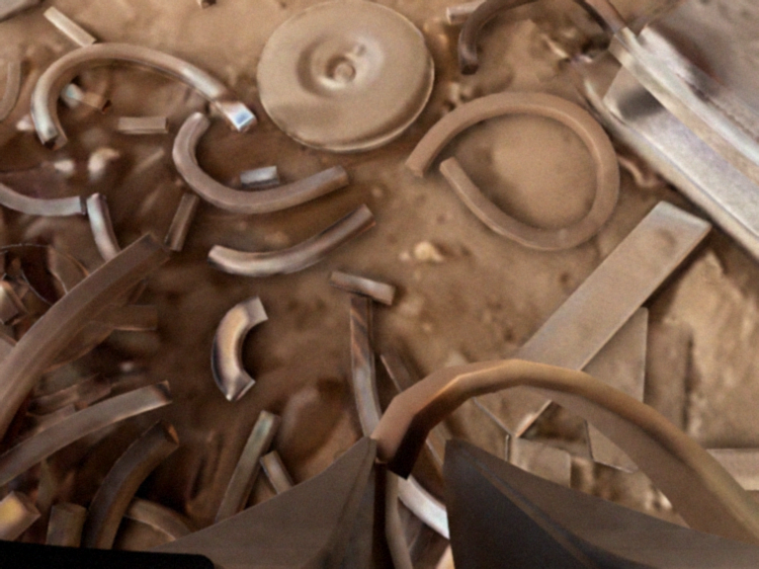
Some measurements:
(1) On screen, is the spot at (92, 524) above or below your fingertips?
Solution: In the image, the spot at (92, 524) is below the fingertips.
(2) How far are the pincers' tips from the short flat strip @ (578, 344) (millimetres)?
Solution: The short flat strip @ (578, 344) lies roughly 159 mm from the fingertips.
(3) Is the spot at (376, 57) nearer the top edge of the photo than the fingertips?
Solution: Yes.
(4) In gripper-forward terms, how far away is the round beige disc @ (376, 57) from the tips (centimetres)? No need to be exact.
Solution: For the fingertips to be even with the round beige disc @ (376, 57), the arm must advance 25 cm.
